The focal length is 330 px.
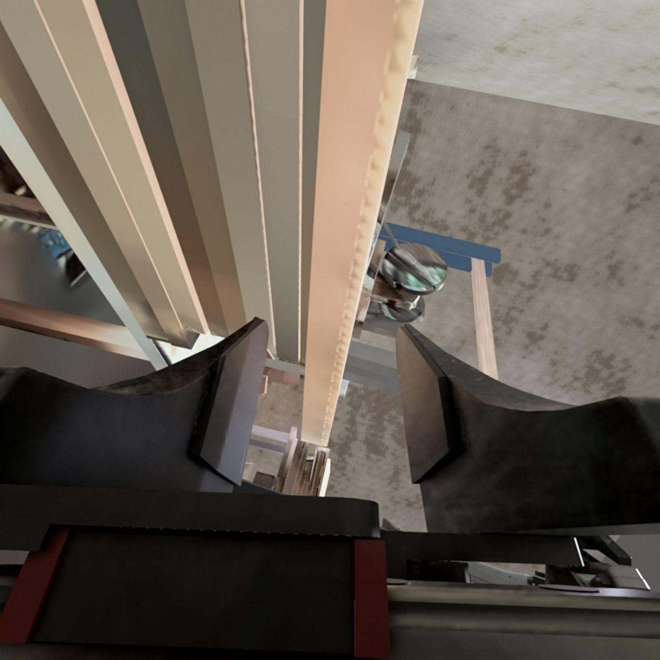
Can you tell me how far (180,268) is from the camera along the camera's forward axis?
0.544ft

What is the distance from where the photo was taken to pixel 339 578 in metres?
0.03

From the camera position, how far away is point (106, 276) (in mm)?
196

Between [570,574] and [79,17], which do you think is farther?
[570,574]

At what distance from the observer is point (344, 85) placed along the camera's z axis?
2.39 inches

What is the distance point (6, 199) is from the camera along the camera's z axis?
46.8cm

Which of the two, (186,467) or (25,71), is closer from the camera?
(186,467)

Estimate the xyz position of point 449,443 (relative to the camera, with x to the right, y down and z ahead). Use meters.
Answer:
(0.030, 0.029, 0.084)

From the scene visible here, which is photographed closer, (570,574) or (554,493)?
(554,493)

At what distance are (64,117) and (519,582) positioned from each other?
107.7 centimetres

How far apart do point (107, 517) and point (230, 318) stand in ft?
0.56

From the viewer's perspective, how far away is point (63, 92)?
0.360 ft

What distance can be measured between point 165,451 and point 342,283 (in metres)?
0.06

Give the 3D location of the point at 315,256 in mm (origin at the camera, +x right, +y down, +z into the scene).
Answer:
(-4, -20, 90)

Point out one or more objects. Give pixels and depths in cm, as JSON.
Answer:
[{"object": "wooden board", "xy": [348, 136], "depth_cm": 6.7}]

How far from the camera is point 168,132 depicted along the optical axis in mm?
118

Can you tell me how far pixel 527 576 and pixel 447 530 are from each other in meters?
0.96

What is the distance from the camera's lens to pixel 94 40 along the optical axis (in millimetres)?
97
